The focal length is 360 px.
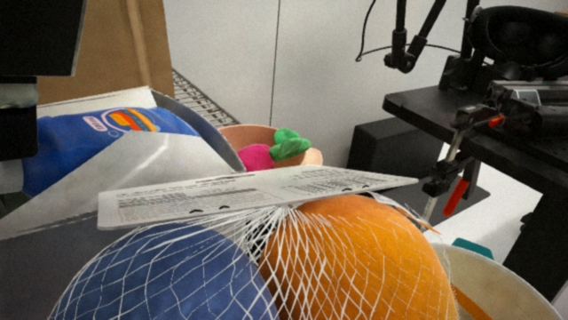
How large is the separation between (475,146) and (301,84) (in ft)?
2.841

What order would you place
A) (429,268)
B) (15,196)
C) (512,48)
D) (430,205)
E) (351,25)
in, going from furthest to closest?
1. (351,25)
2. (512,48)
3. (430,205)
4. (15,196)
5. (429,268)

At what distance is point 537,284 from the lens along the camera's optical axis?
1.788 ft

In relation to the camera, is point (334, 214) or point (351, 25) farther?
point (351, 25)

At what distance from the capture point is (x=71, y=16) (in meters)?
0.121

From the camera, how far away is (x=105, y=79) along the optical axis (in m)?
0.378

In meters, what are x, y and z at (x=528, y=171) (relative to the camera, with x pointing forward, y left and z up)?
(0.441, -0.300, -0.014)

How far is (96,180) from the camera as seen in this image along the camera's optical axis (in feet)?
0.571

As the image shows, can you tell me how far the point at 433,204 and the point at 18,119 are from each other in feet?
1.769

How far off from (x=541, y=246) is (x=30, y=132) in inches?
24.77

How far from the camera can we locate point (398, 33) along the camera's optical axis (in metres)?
0.582

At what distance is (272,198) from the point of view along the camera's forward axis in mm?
108

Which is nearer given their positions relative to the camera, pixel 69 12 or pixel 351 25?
pixel 69 12

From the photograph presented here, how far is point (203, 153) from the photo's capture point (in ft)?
0.693

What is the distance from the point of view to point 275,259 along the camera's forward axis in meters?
0.099

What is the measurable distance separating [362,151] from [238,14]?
0.798 m

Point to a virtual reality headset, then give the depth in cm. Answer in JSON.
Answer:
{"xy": [508, 37], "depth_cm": 61.8}

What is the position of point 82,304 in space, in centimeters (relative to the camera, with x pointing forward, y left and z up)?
(7.3, 4.1, -2.9)
